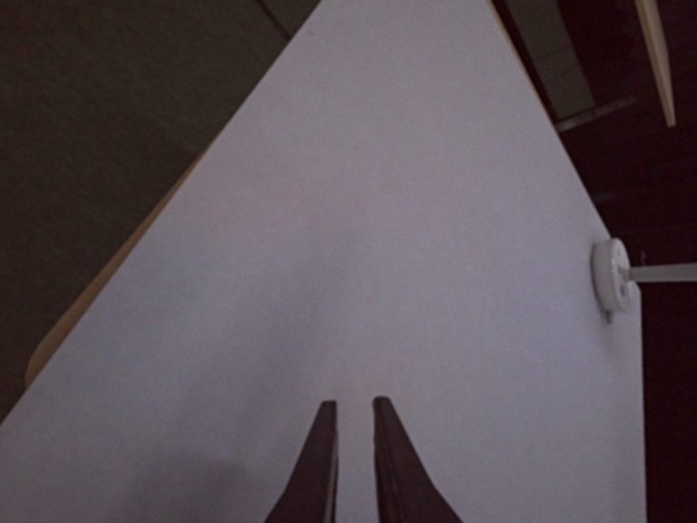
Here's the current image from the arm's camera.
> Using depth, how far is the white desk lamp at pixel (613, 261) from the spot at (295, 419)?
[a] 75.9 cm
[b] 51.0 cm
b
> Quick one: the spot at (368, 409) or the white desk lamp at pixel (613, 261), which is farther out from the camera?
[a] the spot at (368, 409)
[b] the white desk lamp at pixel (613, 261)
b
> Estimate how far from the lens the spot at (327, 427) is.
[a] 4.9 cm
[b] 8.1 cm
b
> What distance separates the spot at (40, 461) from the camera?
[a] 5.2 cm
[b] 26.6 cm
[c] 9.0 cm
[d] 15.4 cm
c
